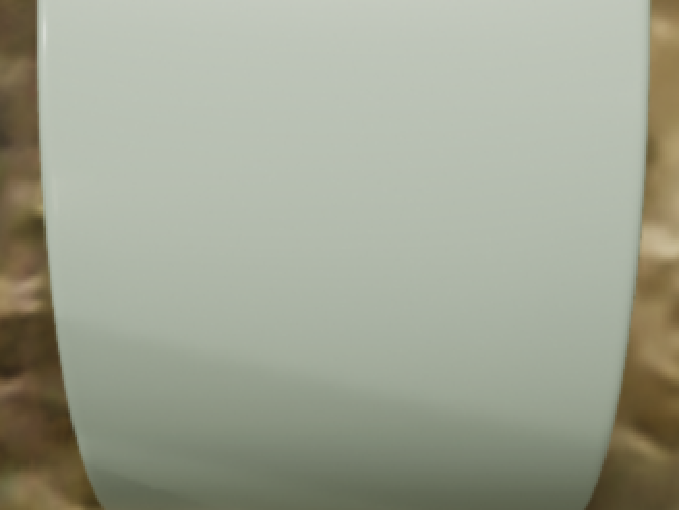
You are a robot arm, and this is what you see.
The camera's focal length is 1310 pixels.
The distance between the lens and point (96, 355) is 11.0 cm.
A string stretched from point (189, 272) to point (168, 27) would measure 2.0 cm.
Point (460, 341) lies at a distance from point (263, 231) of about 1.9 cm.
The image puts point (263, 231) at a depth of 10.5 cm.
